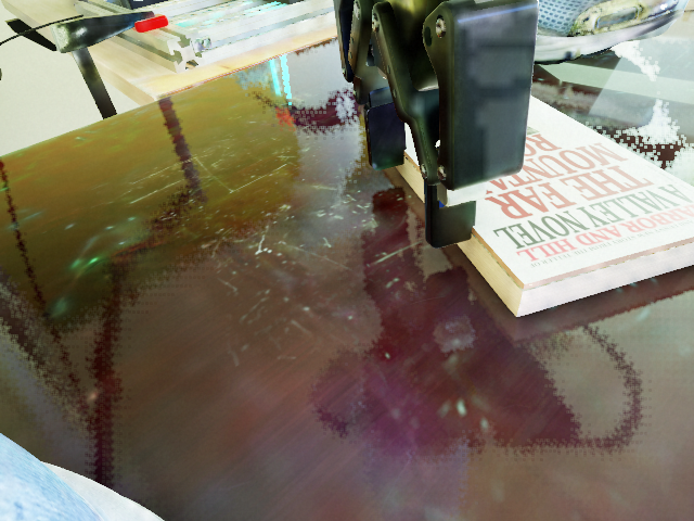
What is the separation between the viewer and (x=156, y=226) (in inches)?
10.79

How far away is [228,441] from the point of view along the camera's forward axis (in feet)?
0.531

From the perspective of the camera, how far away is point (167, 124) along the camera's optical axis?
39.7 centimetres

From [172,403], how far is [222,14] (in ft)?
1.978

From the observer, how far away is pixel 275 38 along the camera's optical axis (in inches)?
24.20

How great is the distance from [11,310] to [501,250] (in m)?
0.231

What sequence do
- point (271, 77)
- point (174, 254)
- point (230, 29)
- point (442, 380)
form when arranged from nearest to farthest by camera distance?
point (442, 380) → point (174, 254) → point (271, 77) → point (230, 29)

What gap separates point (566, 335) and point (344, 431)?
0.302 feet

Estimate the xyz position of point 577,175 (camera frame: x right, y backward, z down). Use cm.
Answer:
(11.4, -23.4, -4.2)

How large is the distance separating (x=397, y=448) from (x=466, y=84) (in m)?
0.116

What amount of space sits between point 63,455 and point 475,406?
0.144 metres

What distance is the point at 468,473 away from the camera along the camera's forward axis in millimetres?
144

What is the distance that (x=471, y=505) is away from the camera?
13.7cm

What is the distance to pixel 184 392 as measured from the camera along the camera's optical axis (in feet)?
0.590

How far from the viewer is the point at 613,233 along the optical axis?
0.196 meters

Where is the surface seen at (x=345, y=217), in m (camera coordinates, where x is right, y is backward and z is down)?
(-0.001, -0.260, -0.024)

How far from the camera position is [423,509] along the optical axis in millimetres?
138

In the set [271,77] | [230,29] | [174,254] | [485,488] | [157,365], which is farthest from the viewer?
[230,29]

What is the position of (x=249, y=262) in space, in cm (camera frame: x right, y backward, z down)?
(-4.9, -23.8, 0.1)

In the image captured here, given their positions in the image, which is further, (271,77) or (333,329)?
(271,77)

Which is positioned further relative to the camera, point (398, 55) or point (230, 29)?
point (230, 29)

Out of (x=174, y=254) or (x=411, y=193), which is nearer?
(x=174, y=254)

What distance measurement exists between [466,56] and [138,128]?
0.338 meters
